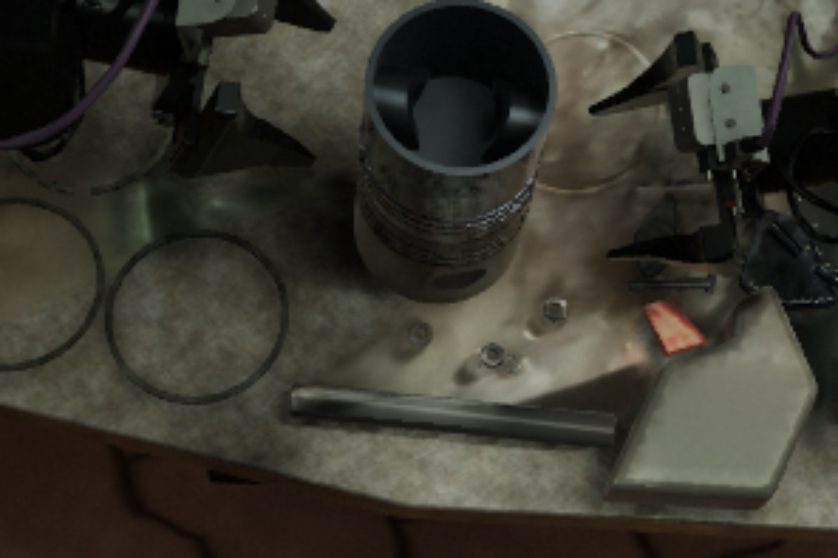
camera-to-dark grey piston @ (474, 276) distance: 1.38 metres.
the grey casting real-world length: 0.14 metres.
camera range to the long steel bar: 1.36 metres.
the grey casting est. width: 0.09 metres.
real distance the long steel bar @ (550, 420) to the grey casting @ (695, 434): 0.09 metres.
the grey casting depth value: 1.35 metres.
